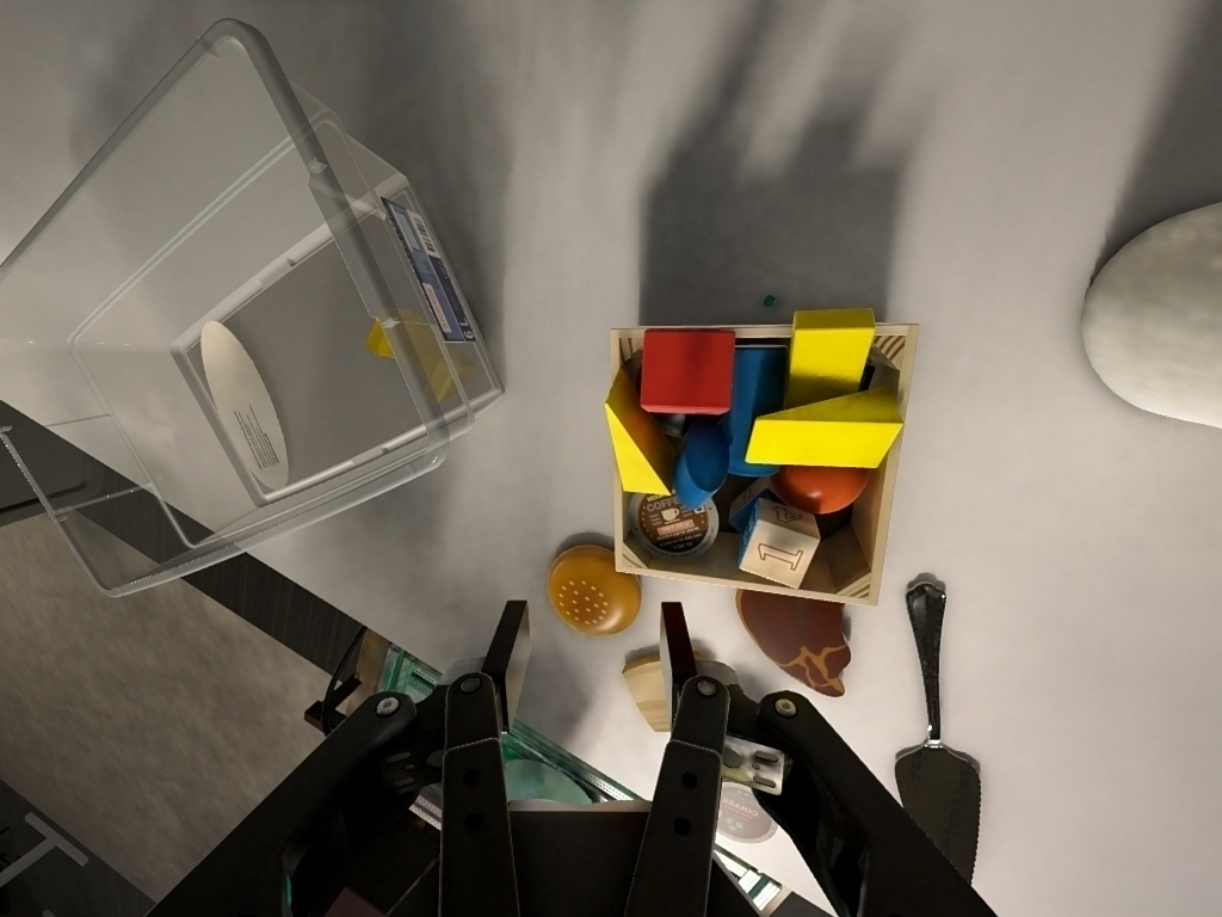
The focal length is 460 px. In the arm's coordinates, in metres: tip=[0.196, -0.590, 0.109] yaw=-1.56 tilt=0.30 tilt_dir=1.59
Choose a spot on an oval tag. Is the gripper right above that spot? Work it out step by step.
Oval tag: pixel (239, 391)
Going straight down, the gripper lands at: (652, 515)
Offset right in the image ~ -0.359 m
Offset up in the image ~ 0.050 m
Image right, in the arm's axes = (cos(yaw), sin(yaw)) = (cos(-1.56), sin(-1.56)) = (0.011, -1.000)
Image up, in the arm's axes = (-sin(yaw), cos(yaw)) = (1.000, 0.011)
Move = offset right * image right + offset up * image up = -0.359 * (0.011, -1.000) + 0.050 * (1.000, 0.011) = (0.046, 0.360) m
Target = tip + move = (0.196, -0.590) + (0.046, 0.360) = (0.242, -0.230) m
Distance to move = sqrt(0.046**2 + 0.360**2) = 0.363 m
Lined up (within 0.02 m)? 0.363 >= 0.02, so no
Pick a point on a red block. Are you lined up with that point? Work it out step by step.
Red block: pixel (670, 380)
Going straight down, the gripper lands at: (652, 515)
Offset right in the image ~ 0.013 m
Offset up in the image ~ 0.079 m
Image right, in the arm's axes = (cos(yaw), sin(yaw)) = (cos(-1.56), sin(-1.56)) = (0.011, -1.000)
Image up, in the arm's axes = (-sin(yaw), cos(yaw)) = (1.000, 0.011)
Move = offset right * image right + offset up * image up = 0.013 * (0.011, -1.000) + 0.079 * (1.000, 0.011) = (0.079, -0.012) m
Target = tip + move = (0.196, -0.590) + (0.079, -0.012) = (0.275, -0.602) m
Distance to move = sqrt(0.079**2 + (-0.012)**2) = 0.080 m
Lined up (within 0.02 m)? 0.080 >= 0.02, so no
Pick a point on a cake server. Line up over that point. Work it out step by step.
Cake server: pixel (933, 776)
Going straight down, the gripper lands at: (652, 515)
Offset right in the image ~ 0.179 m
Offset up in the image ~ -0.178 m
Image right, in the arm's axes = (cos(yaw), sin(yaw)) = (cos(-1.56), sin(-1.56)) = (0.011, -1.000)
Image up, in the arm's axes = (-sin(yaw), cos(yaw)) = (1.000, 0.011)
Move = offset right * image right + offset up * image up = 0.179 * (0.011, -1.000) + (-0.178) * (1.000, 0.011) = (-0.176, -0.181) m
Target = tip + move = (0.196, -0.590) + (-0.176, -0.181) = (0.020, -0.771) m
Distance to move = sqrt((-0.176)**2 + (-0.181)**2) = 0.252 m
Lined up already (within 0.02 m)? 0.252 >= 0.02, so no
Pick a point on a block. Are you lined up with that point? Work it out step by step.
Block: pixel (771, 543)
Going straight down, the gripper lands at: (652, 515)
Offset right in the image ~ 0.062 m
Offset up in the image ~ -0.001 m
Image right, in the arm's axes = (cos(yaw), sin(yaw)) = (cos(-1.56), sin(-1.56)) = (0.011, -1.000)
Image up, in the arm's axes = (-sin(yaw), cos(yaw)) = (1.000, 0.011)
Move = offset right * image right + offset up * image up = 0.062 * (0.011, -1.000) + (-0.001) * (1.000, 0.011) = (0.000, -0.062) m
Target = tip + move = (0.196, -0.590) + (0.000, -0.062) = (0.196, -0.652) m
Distance to move = sqrt(0.000**2 + (-0.062)**2) = 0.062 m
Lined up (within 0.02 m)? 0.062 >= 0.02, so no
